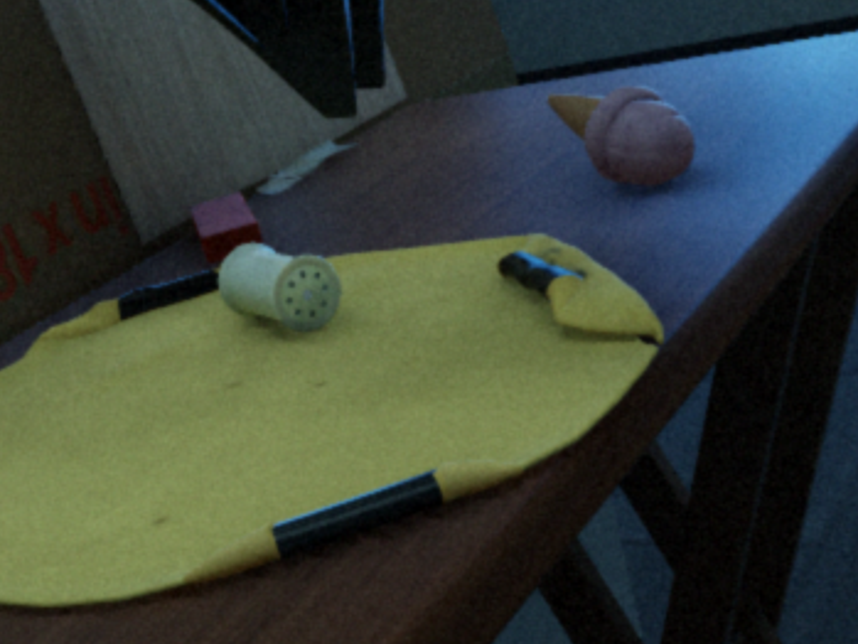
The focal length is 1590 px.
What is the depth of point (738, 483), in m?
0.787
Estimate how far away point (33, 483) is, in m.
0.524
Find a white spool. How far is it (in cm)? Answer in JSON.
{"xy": [269, 288], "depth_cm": 59.9}
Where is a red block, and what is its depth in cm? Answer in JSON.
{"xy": [229, 215], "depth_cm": 79.3}
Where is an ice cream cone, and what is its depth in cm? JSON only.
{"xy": [662, 146], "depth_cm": 65.5}
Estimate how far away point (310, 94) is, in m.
0.587
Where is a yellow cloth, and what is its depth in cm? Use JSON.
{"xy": [133, 401], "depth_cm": 57.9}
